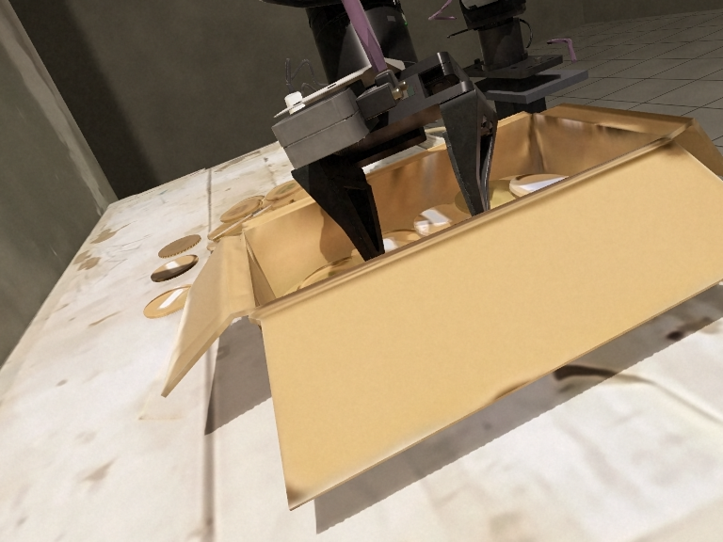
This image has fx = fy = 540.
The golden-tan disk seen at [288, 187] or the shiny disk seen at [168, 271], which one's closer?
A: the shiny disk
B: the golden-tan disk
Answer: A
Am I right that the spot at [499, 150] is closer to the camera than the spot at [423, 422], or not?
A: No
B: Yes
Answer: A
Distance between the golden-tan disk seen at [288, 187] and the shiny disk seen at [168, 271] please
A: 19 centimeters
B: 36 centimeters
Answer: A
